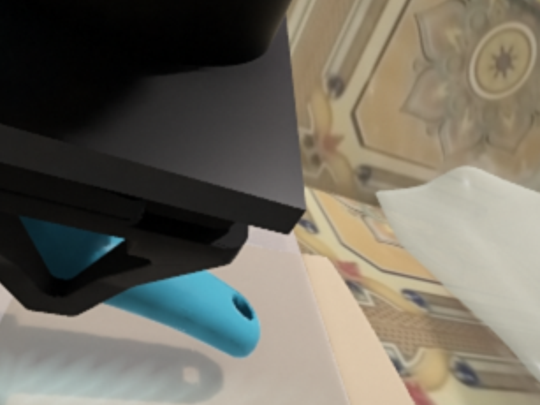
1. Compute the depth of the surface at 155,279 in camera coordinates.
Approx. 11.2 centimetres.
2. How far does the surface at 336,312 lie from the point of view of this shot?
Approx. 25.3 centimetres.
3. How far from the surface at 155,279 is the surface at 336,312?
Approx. 16.2 centimetres.
